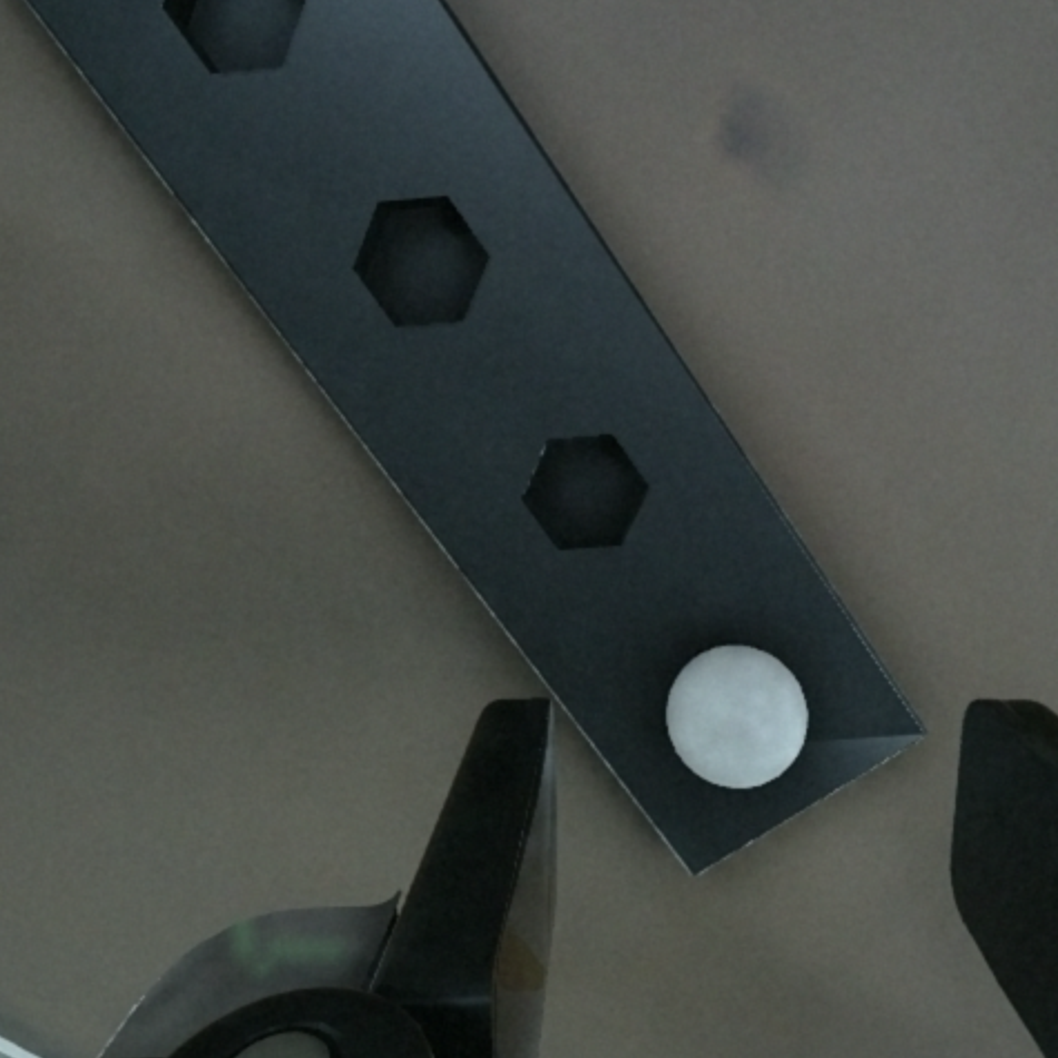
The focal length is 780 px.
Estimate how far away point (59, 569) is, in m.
0.124
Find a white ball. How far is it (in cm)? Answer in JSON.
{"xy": [747, 693], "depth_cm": 10.3}
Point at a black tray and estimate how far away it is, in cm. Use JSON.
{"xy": [609, 506], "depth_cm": 11.8}
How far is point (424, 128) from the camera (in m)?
0.101
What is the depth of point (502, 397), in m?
0.108
